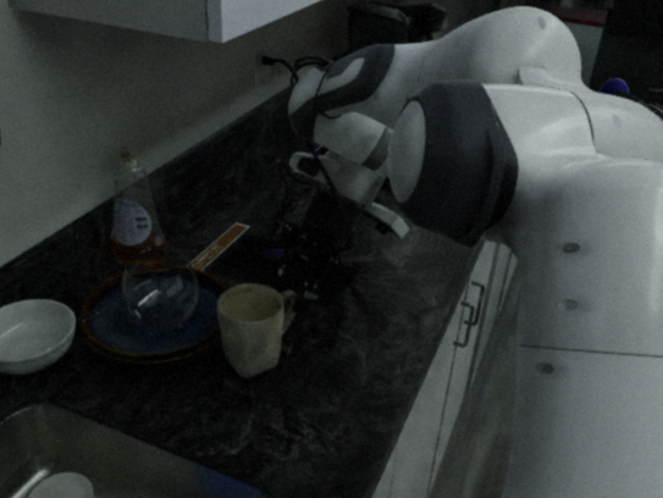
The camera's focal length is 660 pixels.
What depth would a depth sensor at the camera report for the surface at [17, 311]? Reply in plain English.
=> The distance between the lens and the surface at [17, 311] is 100 centimeters.
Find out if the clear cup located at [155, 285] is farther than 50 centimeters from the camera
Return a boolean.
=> true
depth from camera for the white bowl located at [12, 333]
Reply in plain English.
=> Seen from the camera, the white bowl located at [12, 333] lies at a depth of 99 centimeters.
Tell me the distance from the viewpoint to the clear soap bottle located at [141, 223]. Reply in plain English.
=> In camera coordinates, the clear soap bottle located at [141, 223] has a depth of 114 centimeters.
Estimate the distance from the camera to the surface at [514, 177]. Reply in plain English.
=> Seen from the camera, the surface at [514, 177] lies at a depth of 39 centimeters.
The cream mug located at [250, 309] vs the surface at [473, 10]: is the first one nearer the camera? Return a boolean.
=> true
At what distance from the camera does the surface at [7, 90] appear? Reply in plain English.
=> The range from the camera to the surface at [7, 90] is 91 centimeters.
